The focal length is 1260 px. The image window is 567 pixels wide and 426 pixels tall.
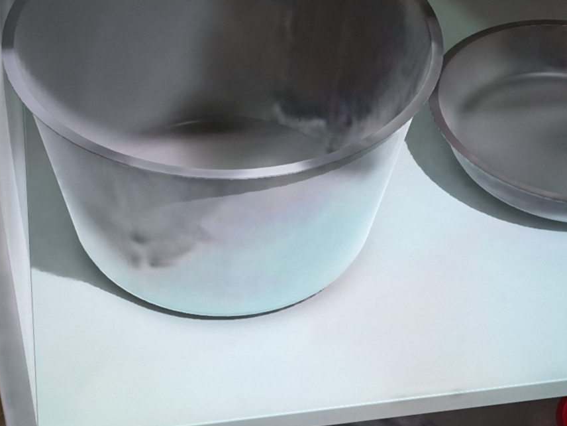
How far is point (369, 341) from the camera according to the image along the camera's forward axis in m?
0.776

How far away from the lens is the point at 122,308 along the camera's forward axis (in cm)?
78.7

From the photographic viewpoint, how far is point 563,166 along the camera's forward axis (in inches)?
35.29

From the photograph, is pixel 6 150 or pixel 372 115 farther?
pixel 372 115

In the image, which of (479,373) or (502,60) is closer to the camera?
(479,373)

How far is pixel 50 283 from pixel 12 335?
0.141 meters

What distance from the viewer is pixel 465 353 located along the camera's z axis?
2.531ft

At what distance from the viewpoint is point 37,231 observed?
32.83 inches

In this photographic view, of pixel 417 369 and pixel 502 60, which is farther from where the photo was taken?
pixel 502 60

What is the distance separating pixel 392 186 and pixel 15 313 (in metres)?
0.321

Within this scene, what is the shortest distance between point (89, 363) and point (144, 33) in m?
0.240

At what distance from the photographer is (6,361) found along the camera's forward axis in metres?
0.674

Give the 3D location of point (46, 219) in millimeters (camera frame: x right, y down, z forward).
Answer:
(-159, 5, 842)

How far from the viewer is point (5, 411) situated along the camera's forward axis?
2.306 feet

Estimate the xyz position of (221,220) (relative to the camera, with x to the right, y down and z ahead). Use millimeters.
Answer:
(-34, 4, 694)

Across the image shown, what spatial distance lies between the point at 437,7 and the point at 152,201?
0.435 m

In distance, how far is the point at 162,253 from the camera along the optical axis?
0.728 metres

